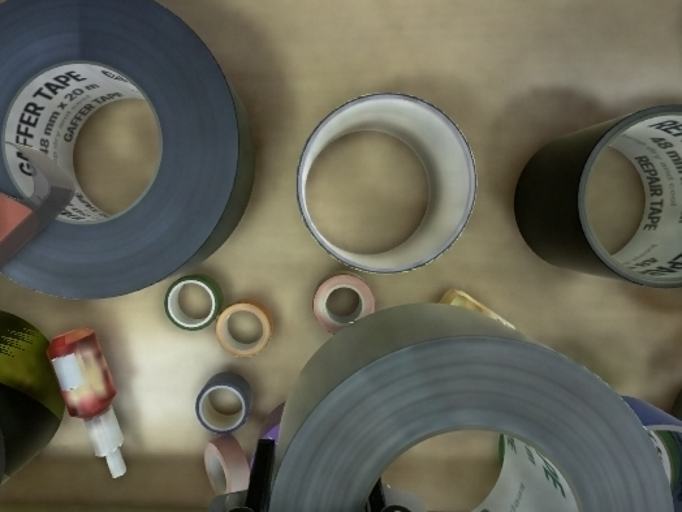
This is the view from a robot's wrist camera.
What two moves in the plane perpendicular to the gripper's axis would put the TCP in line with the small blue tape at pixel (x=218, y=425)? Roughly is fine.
6 cm left, 2 cm down.

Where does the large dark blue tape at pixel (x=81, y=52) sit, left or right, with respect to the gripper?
Left.

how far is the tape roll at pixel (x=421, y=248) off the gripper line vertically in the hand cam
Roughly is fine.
9 cm up.

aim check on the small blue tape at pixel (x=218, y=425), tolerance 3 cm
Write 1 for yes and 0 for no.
0

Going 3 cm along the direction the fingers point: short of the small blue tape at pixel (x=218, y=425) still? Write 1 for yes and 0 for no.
1

